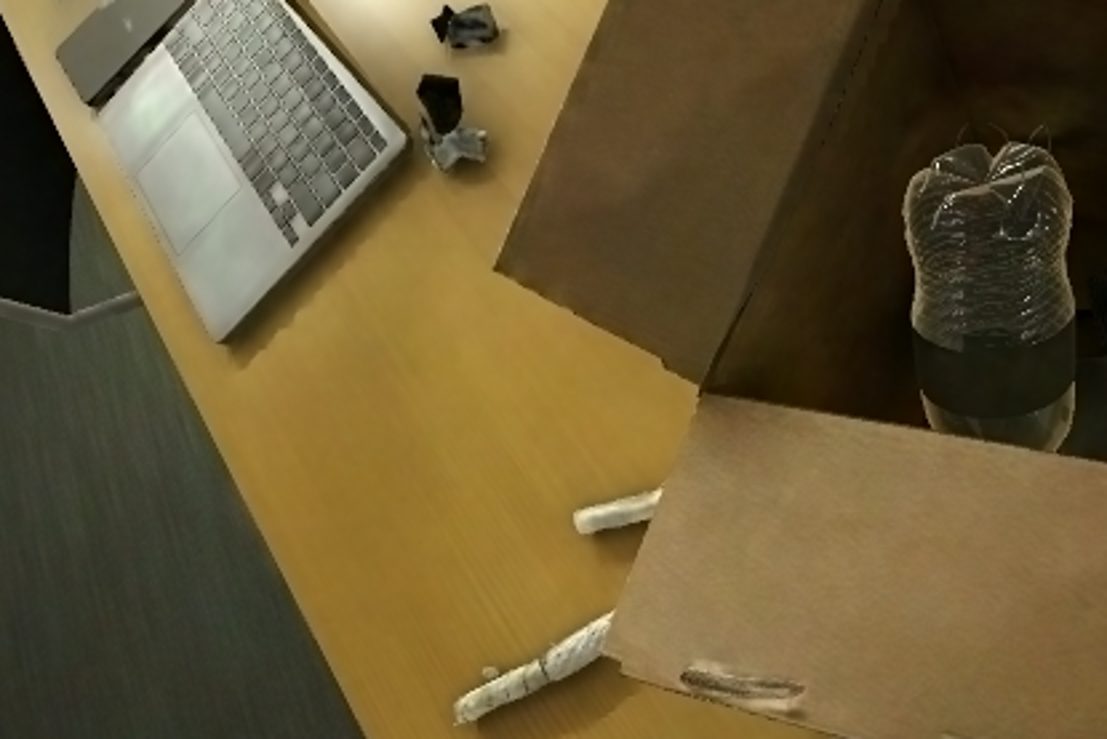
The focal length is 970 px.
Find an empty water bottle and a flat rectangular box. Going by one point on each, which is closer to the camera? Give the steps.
Empty water bottle: at (982, 292), depth ≈ 36.4 cm
Flat rectangular box: at (129, 20), depth ≈ 89.1 cm
Depths: 36.4 < 89.1
Answer: empty water bottle
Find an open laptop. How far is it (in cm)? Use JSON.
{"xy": [300, 121], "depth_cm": 75.0}
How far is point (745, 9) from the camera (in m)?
0.30
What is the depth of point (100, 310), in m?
1.18
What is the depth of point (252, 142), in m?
0.77
